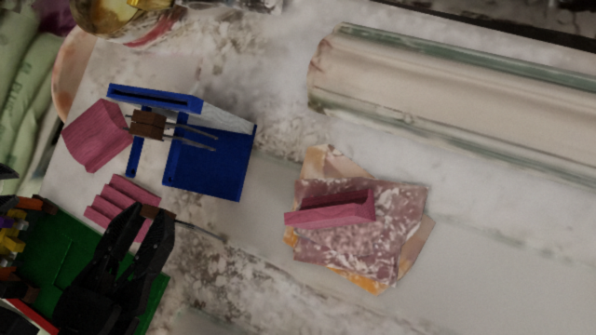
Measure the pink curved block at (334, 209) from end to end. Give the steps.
Actual size ≈ 11.1 cm
Edges: (284, 216), (374, 204)
Size in the image = √((374 − 284)² + (216 − 204)²) = 91 px
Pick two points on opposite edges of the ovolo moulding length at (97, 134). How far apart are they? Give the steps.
Actual size ≈ 9.9 cm
Edges: (71, 156), (122, 115)
Size in the image = √((122 − 71)² + (156 − 115)²) = 65 px
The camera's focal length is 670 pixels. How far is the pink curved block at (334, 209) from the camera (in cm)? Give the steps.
Distance = focal length × actual size ÷ size in the image = 670 × 11.1 ÷ 91 = 81.7 cm
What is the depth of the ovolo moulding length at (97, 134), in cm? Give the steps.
Distance = focal length × actual size ÷ size in the image = 670 × 9.9 ÷ 65 = 102.0 cm
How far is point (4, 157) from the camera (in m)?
1.871
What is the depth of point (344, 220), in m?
0.794
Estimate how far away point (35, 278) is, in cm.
105.3
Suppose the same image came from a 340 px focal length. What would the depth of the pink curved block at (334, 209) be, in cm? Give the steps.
Distance = focal length × actual size ÷ size in the image = 340 × 11.1 ÷ 91 = 41.5 cm
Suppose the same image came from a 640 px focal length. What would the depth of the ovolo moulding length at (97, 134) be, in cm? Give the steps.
Distance = focal length × actual size ÷ size in the image = 640 × 9.9 ÷ 65 = 97.5 cm
